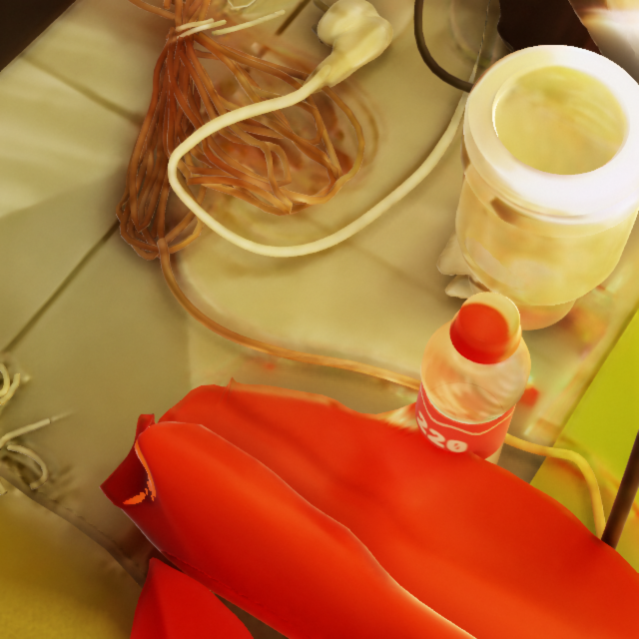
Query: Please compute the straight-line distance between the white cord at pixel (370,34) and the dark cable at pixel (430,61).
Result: roughly 5 cm
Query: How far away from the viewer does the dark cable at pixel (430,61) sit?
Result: roughly 115 cm
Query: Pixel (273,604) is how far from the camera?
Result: roughly 93 cm
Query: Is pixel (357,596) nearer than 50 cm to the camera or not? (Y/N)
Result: N
